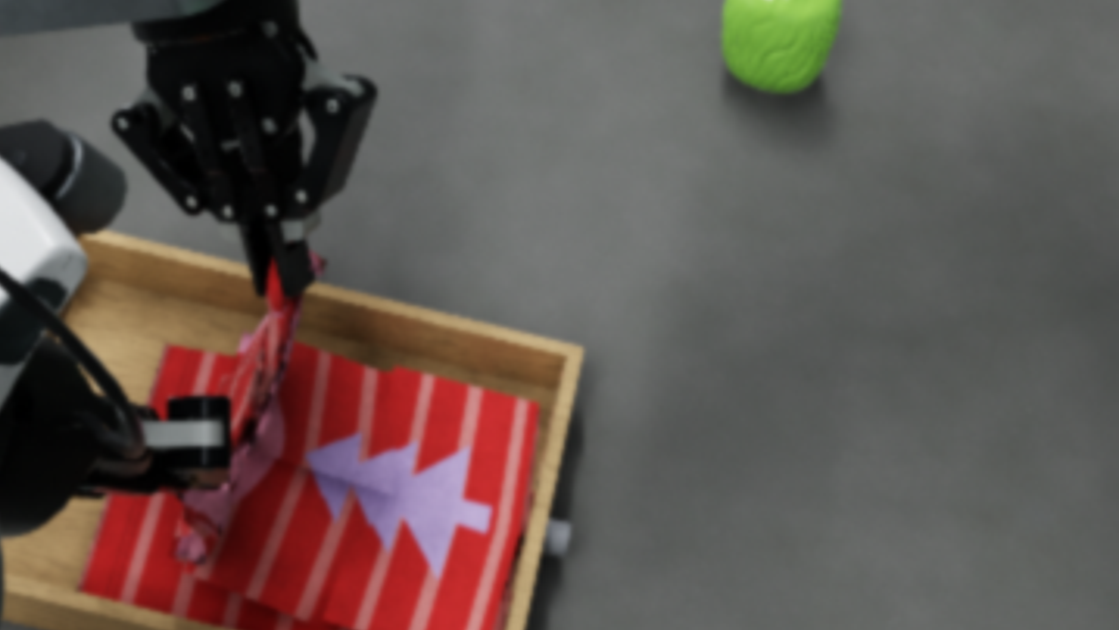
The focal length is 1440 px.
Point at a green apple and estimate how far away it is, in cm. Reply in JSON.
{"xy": [774, 51], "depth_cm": 88.8}
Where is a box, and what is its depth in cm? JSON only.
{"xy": [525, 363], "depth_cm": 78.0}
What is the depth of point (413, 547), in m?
0.714
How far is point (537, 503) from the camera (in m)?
0.718
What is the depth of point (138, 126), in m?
0.661
